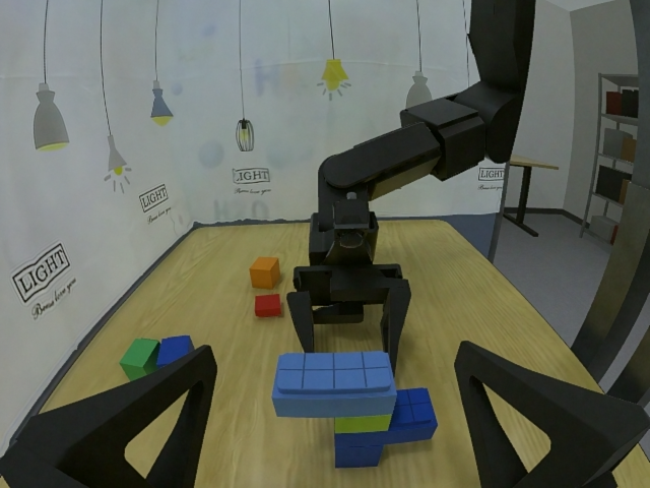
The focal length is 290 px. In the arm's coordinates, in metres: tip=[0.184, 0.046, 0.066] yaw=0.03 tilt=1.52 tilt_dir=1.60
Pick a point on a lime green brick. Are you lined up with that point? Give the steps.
Lime green brick: at (379, 422)
Going straight down, the gripper lands at: (336, 479)
Error right in the image ≈ 0.024 m
Error up in the image ≈ 0.010 m
Image right, in the arm's axes = (cos(yaw), sin(yaw)) = (cos(0.03), sin(0.03)) = (1.000, 0.030)
Image up, in the arm's axes = (-sin(yaw), cos(yaw)) = (-0.030, 1.000)
Move = error right × image right + error up × image up = 0.024 × (1.000, 0.030) + 0.010 × (-0.030, 1.000) = (0.024, 0.011) m
Goal = tip + move = (0.184, 0.046) + (0.024, 0.011) = (0.208, 0.057) m
Distance to move = √(0.024² + 0.011²) = 0.026 m
Lined up (within 0.02 m)? 0.026 ≥ 0.02, so no
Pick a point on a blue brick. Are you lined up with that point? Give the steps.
Blue brick: at (366, 460)
Going straight down, the gripper lands at: (336, 479)
Error right in the image ≈ 0.021 m
Error up in the image ≈ 0.009 m
Image right, in the arm's axes = (cos(yaw), sin(yaw)) = (cos(0.03), sin(0.03)) = (1.000, 0.030)
Image up, in the arm's axes = (-sin(yaw), cos(yaw)) = (-0.030, 1.000)
Move = error right × image right + error up × image up = 0.021 × (1.000, 0.030) + 0.009 × (-0.030, 1.000) = (0.021, 0.010) m
Goal = tip + move = (0.184, 0.046) + (0.021, 0.010) = (0.205, 0.056) m
Distance to move = √(0.021² + 0.010²) = 0.023 m
Lined up (within 0.02 m)? 0.023 ≥ 0.02, so no
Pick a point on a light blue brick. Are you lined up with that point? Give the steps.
Light blue brick: at (369, 376)
Going straight down, the gripper lands at: (336, 479)
Error right in the image ≈ 0.018 m
Error up in the image ≈ 0.020 m
Image right, in the arm's axes = (cos(yaw), sin(yaw)) = (cos(0.03), sin(0.03)) = (1.000, 0.030)
Image up, in the arm's axes = (-sin(yaw), cos(yaw)) = (-0.030, 1.000)
Move = error right × image right + error up × image up = 0.018 × (1.000, 0.030) + 0.020 × (-0.030, 1.000) = (0.017, 0.021) m
Goal = tip + move = (0.184, 0.046) + (0.017, 0.021) = (0.201, 0.067) m
Distance to move = √(0.017² + 0.021²) = 0.027 m
Lined up (within 0.02 m)? 0.027 ≥ 0.02, so no
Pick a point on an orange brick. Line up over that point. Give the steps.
Orange brick: at (263, 277)
Going straight down, the gripper lands at: (336, 479)
Error right in the image ≈ -0.095 m
Error up in the image ≈ 0.264 m
Image right, in the arm's axes = (cos(yaw), sin(yaw)) = (cos(0.03), sin(0.03)) = (1.000, 0.030)
Image up, in the arm's axes = (-sin(yaw), cos(yaw)) = (-0.030, 1.000)
Move = error right × image right + error up × image up = -0.095 × (1.000, 0.030) + 0.264 × (-0.030, 1.000) = (-0.103, 0.261) m
Goal = tip + move = (0.184, 0.046) + (-0.103, 0.261) = (0.081, 0.307) m
Distance to move = √((-0.103)² + 0.261²) = 0.281 m
Lined up before the move (within 0.02 m)? 0.281 ≥ 0.02, so no
